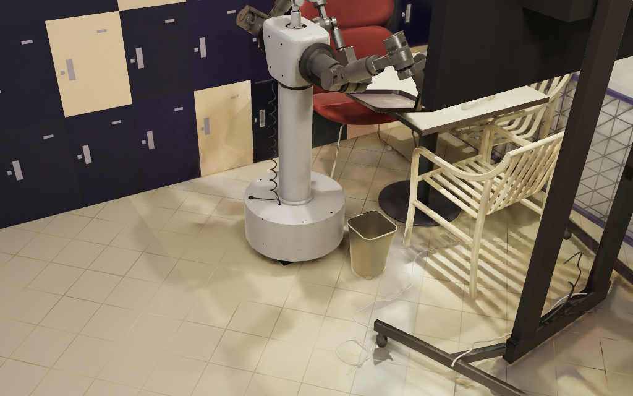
Seen from the camera, of the beige bin at (376,244) and point (153,129) the further one is point (153,129).
Looking through the camera, the cream slatted chair at (518,197) is about 9.8 ft away.
The z-distance from the camera to point (617,104) is 10.7 ft.
Point (130,245) lies at roughly 10.8 ft from the camera.
Seen from the camera, point (622,120) lies further off than point (574,4) by about 4.6 ft.
From the viewpoint of this photo, point (60,142) is 10.9 ft away.
Seen from the camera, point (300,26) lies at a depth of 8.9 ft.
Measured in 3D, the distance from point (300,26) to the cream slatted chair at (518,197) is 4.2 ft.
